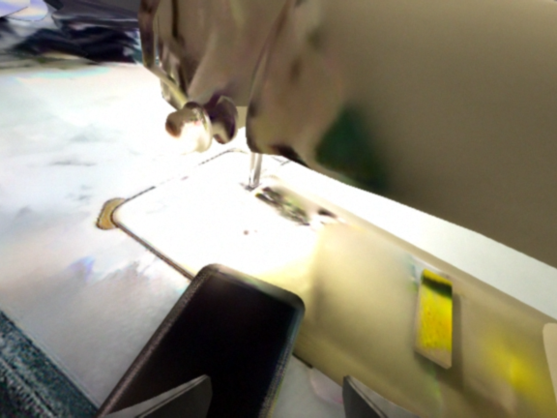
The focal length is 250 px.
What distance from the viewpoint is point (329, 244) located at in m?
0.262

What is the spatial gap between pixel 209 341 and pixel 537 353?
276mm

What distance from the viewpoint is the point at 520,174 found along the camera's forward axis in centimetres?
9.3

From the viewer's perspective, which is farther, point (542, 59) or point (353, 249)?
point (353, 249)

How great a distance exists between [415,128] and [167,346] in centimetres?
18.6

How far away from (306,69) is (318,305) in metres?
0.174

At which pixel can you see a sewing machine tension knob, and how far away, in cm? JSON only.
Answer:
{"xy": [192, 137], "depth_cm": 14.2}

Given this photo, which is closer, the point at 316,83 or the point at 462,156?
the point at 462,156

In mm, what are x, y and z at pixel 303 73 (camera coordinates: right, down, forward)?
(14, -69, 127)

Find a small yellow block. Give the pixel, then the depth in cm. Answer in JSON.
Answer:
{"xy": [429, 336], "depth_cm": 19.3}

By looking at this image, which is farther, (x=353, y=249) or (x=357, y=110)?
(x=353, y=249)

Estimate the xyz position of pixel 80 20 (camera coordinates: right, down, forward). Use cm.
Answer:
(-35.2, -34.0, 49.0)

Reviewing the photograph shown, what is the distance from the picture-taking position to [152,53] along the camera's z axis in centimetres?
13.3

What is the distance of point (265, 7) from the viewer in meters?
0.124

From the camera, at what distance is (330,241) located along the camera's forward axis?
0.265m

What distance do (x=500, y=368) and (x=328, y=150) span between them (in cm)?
22.9

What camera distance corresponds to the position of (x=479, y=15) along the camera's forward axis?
0.086 meters

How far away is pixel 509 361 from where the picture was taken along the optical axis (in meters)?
0.195

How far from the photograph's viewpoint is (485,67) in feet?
0.283
